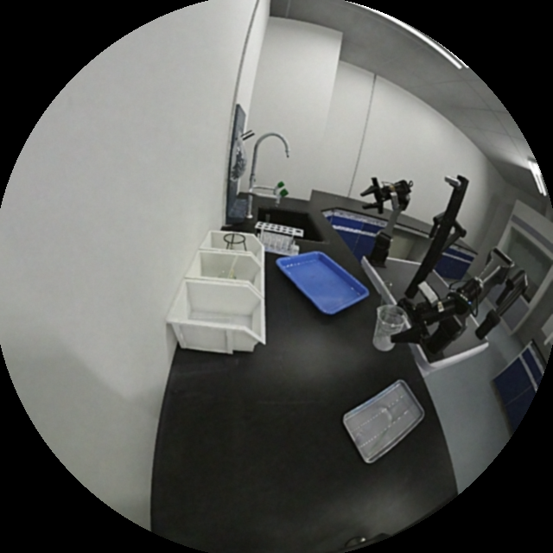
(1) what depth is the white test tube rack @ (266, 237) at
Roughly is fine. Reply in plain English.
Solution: 38 inches, roughly.
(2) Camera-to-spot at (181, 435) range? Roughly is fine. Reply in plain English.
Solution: Somewhere near 11 inches.
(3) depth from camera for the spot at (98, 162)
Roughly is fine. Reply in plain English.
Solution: Approximately 5 inches.
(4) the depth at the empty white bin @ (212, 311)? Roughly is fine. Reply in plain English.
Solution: That's 23 inches.
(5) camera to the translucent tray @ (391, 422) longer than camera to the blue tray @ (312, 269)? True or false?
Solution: False
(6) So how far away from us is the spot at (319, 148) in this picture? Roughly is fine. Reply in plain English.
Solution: Roughly 62 inches from the viewpoint.
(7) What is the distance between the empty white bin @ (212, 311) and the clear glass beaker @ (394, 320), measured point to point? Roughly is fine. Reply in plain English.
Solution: roughly 21 inches
